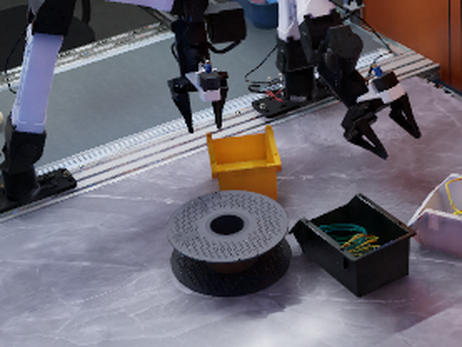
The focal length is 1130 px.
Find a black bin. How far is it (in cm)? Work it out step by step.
Position in the image: (384, 259)
Edges: (325, 213), (401, 277)
Size in pixels = √((401 - 325)² + (277 - 213)²) = 99 px
Actual size ≈ 16.6 cm
Distance from the camera = focal length × actual size / size in pixels = 1130 × 16.6 / 99 = 189.5 cm
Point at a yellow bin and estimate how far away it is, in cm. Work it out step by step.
Position in the image: (256, 152)
Edges: (210, 169), (280, 161)
Size in pixels = √((280 - 210)² + (169 - 161)²) = 70 px
Actual size ≈ 12.1 cm
Distance from the camera = focal length × actual size / size in pixels = 1130 × 12.1 / 70 = 195.3 cm
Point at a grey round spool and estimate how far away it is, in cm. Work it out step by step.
Position in the image: (219, 227)
Edges: (173, 249), (284, 238)
Size in pixels = √((284 - 173)² + (249 - 238)²) = 112 px
Actual size ≈ 17.6 cm
Distance from the camera = focal length × actual size / size in pixels = 1130 × 17.6 / 112 = 177.6 cm
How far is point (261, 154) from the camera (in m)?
2.118
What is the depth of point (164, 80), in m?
2.472
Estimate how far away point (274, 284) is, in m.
1.787
